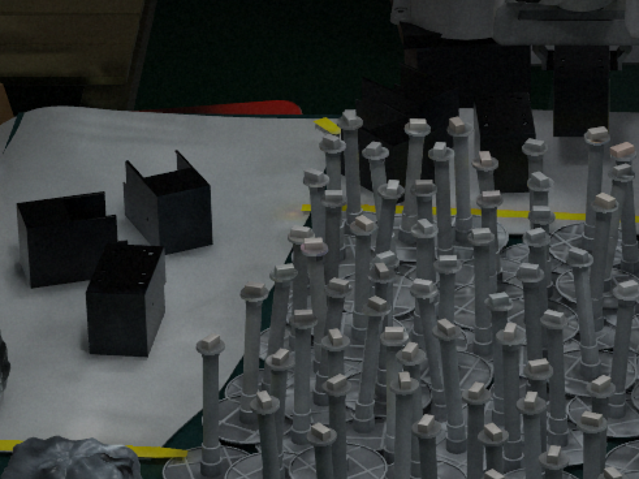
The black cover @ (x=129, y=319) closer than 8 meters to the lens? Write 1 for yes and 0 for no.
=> 1
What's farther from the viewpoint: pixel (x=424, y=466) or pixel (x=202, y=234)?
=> That would be pixel (x=202, y=234).
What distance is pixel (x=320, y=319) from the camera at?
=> Maybe 3.60 meters.
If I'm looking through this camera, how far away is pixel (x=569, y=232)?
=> It's 3.88 meters away.
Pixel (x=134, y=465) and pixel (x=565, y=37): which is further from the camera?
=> I think pixel (x=565, y=37).
